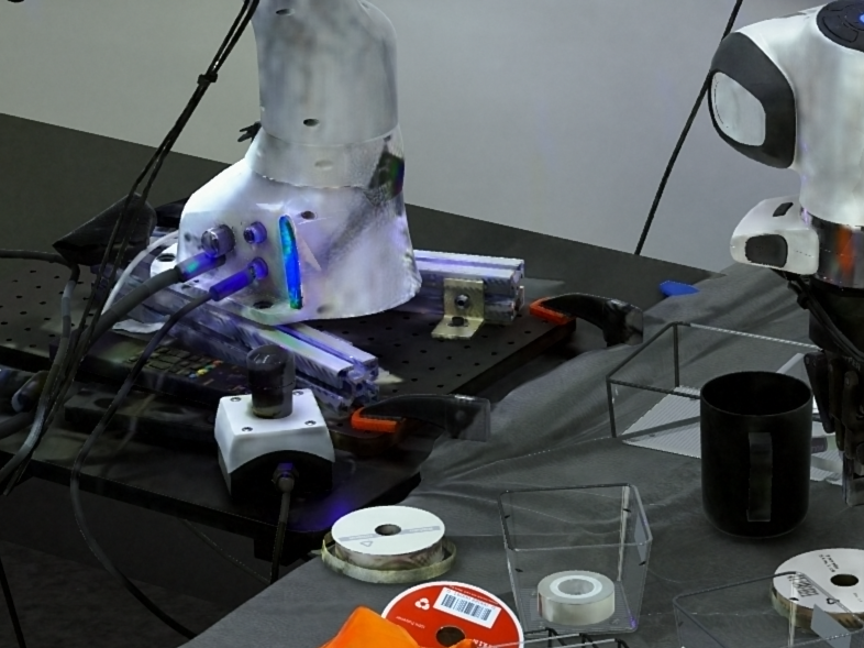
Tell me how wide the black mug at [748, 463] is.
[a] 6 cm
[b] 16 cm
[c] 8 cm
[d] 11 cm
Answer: [c] 8 cm
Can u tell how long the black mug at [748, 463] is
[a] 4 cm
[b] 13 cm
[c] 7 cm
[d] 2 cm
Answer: [b] 13 cm
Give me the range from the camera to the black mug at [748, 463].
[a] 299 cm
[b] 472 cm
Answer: [a] 299 cm
